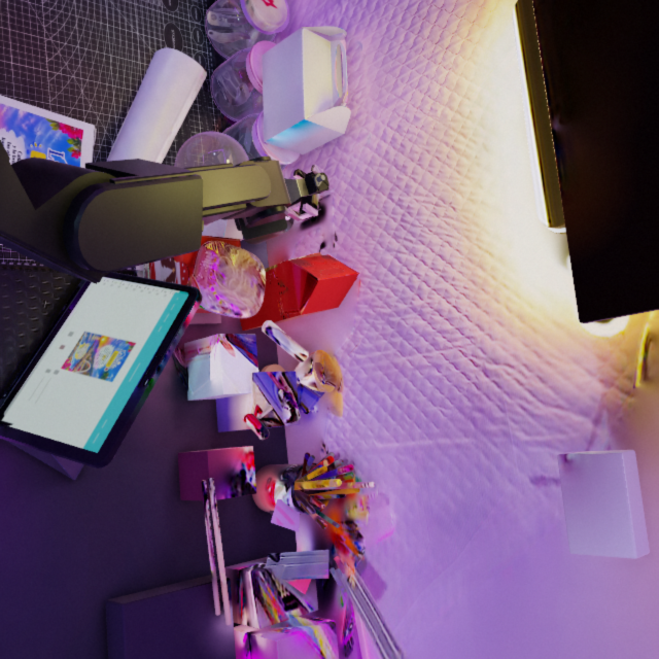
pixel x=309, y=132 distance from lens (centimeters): 111.9
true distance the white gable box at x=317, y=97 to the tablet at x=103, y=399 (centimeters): 54.1
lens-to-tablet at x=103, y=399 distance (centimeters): 89.0
